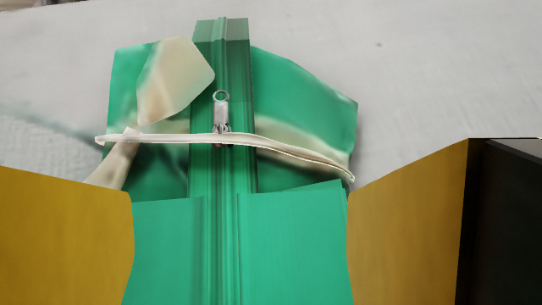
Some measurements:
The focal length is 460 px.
straight-line distance the spot at pixel column 320, row 180 to the spot at pixel column 168, row 272 (inches) = 3
distant one of the spot at pixel column 168, row 272, the spot at pixel column 107, row 272 = spot at pixel column 168, row 272
farther item, the spot at pixel column 379, row 285 vs the spot at pixel column 320, row 180 = spot at pixel column 320, row 180
